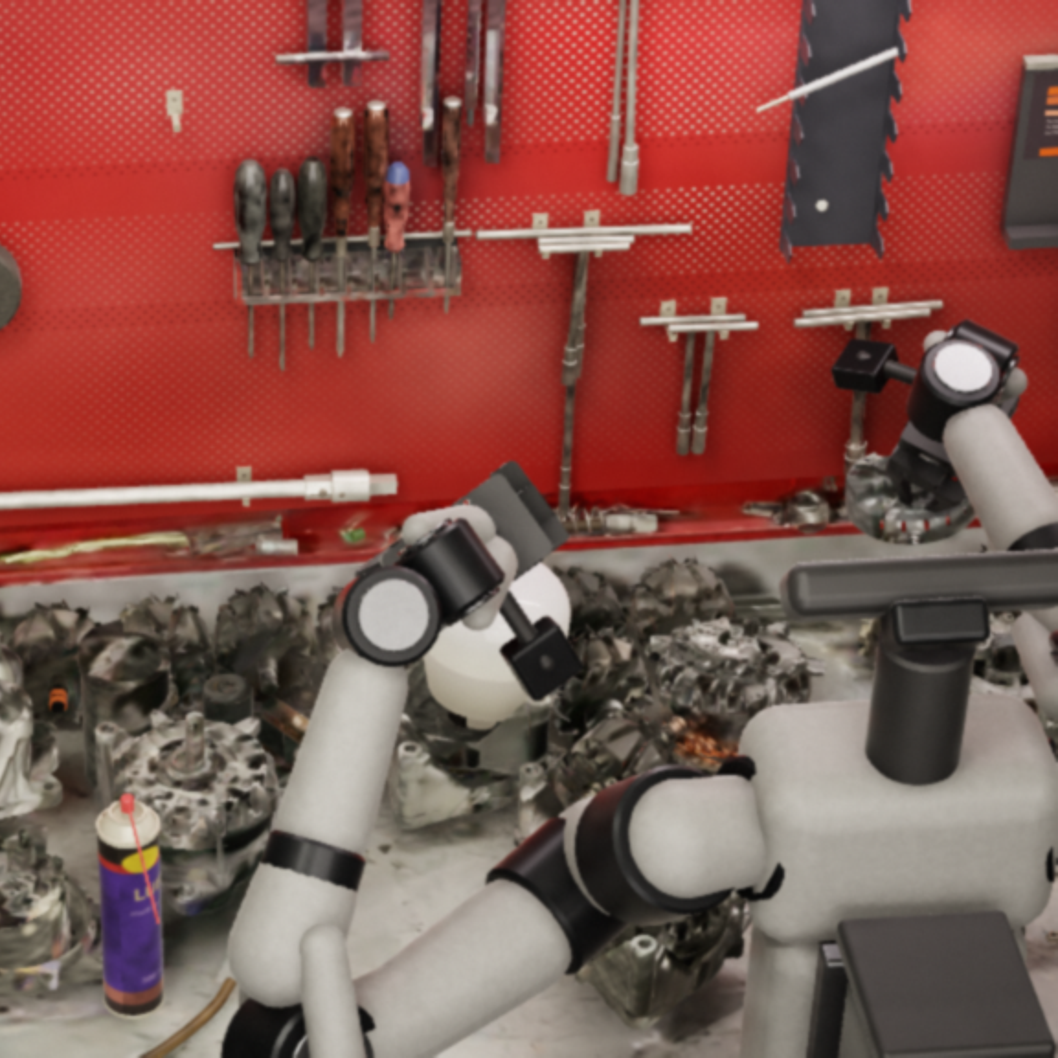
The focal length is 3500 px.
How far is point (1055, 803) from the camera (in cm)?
220.8
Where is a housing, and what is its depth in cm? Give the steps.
Position in the image: (17, 908)
Opposite edges: (4, 825), (4, 997)
Apparent size = 997 - 825 = 172 px
Actual size ≈ 13.7 cm
Depth = focal length · actual size / apparent size = 3500 · 13.7 / 172 = 278.8 cm
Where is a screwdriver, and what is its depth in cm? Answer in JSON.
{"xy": [393, 204], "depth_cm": 282.3}
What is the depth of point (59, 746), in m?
3.002
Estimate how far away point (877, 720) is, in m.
2.186
